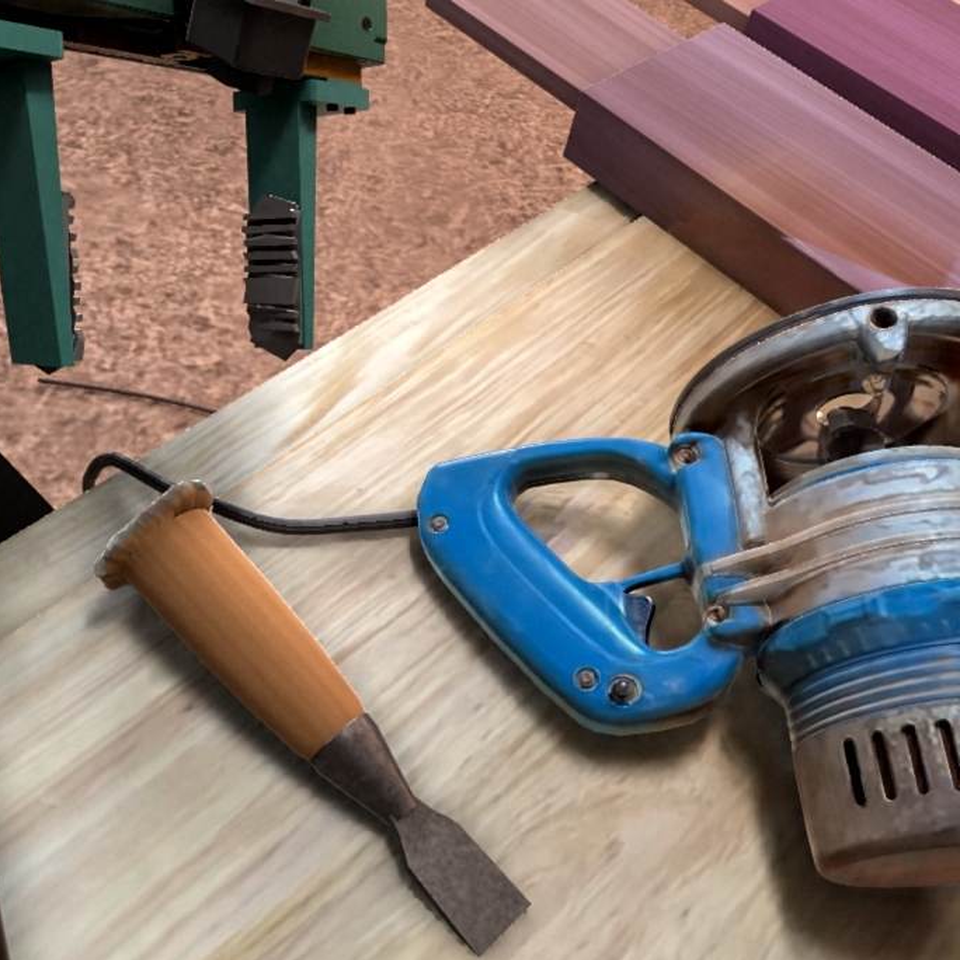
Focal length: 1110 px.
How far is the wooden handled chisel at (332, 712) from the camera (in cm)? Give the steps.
Physical size ≈ 19.7 cm
Edge pixels: (136, 516), (527, 907)
Size in the image = sqrt((527 - 136)^2 + (907 - 516)^2) = 553 px
Depth = focal length * physical size / size in the image = 1110 * 19.7 / 553 = 39.5 cm
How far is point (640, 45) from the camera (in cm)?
67.4
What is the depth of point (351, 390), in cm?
52.9
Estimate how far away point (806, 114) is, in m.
0.63
